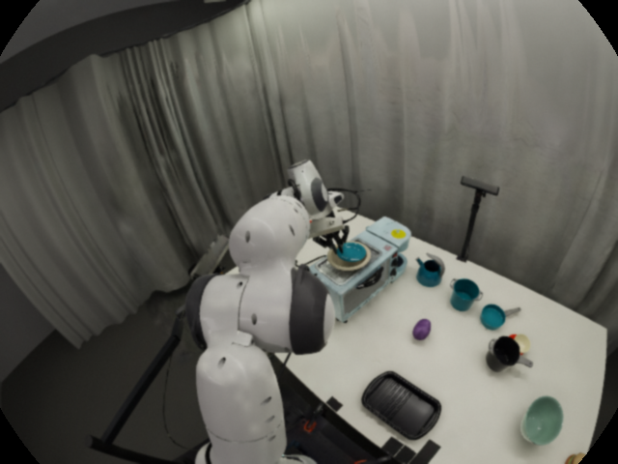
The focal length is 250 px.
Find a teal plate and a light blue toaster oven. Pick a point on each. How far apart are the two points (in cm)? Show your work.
Teal plate: at (350, 254), depth ≈ 86.2 cm
Light blue toaster oven: at (360, 285), depth ≈ 80.3 cm
Gap across the image ≈ 10.4 cm
Depth gap = 86.2 − 80.3 = 5.9 cm
Distance = √(gap across the image² + depth gap²) = √(10.4² + 5.9²) = 12.0 cm
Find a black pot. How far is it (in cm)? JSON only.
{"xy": [506, 350], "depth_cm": 61.4}
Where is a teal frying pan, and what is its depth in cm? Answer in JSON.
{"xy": [491, 312], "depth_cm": 76.9}
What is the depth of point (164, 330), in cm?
186.6
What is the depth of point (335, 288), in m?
0.796
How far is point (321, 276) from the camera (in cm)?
84.9
